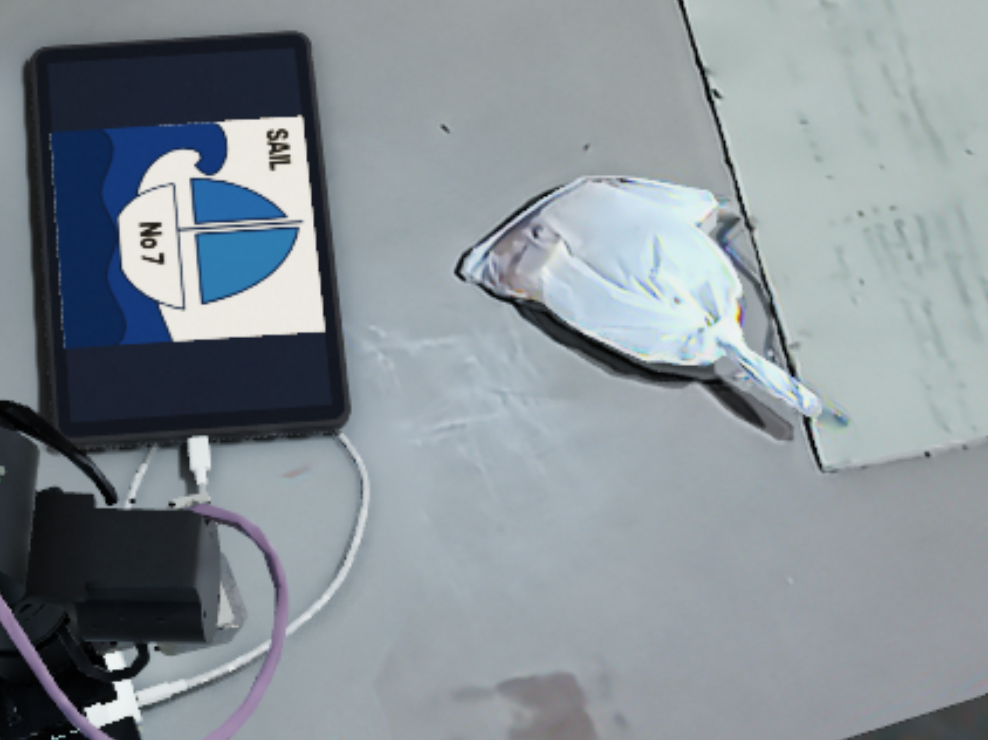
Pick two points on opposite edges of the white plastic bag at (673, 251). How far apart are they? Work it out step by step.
True size ≈ 10.3 cm
Edges: (637, 358), (695, 189)
Apparent size = √((695 - 637)² + (358 - 189)²) = 179 px
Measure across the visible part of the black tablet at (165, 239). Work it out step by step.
True size ≈ 16.2 cm
Edges: (42, 248), (331, 229)
Apparent size = √((331 - 42)² + (248 - 229)²) = 290 px
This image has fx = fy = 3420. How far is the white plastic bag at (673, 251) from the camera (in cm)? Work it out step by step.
Depth = focal length · true size / apparent size = 3420 · 10.3 / 179 = 196.8 cm
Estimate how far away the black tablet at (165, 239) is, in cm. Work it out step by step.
Depth = focal length · true size / apparent size = 3420 · 16.2 / 290 = 191.0 cm
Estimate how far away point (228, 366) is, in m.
1.869
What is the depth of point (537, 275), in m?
1.895
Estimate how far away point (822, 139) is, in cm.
195.3
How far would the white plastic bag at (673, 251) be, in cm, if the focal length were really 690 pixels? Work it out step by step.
Depth = focal length · true size / apparent size = 690 · 10.3 / 179 = 39.7 cm
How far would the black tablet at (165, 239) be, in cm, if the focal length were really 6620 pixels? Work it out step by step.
Depth = focal length · true size / apparent size = 6620 · 16.2 / 290 = 369.8 cm
